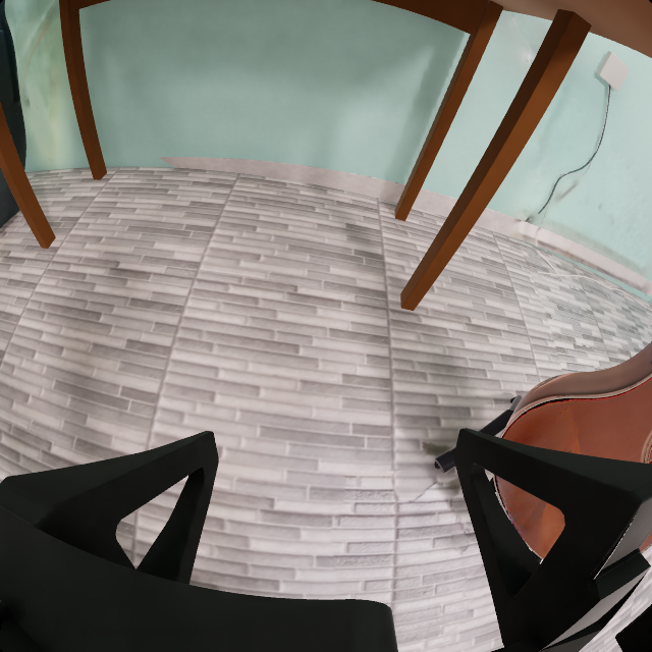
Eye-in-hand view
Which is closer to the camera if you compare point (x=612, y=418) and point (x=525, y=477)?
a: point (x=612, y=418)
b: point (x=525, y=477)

b

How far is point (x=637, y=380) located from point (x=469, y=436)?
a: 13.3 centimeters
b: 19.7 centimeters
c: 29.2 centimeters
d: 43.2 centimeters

c

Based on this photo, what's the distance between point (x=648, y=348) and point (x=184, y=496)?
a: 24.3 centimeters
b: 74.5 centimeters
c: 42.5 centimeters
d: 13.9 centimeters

c

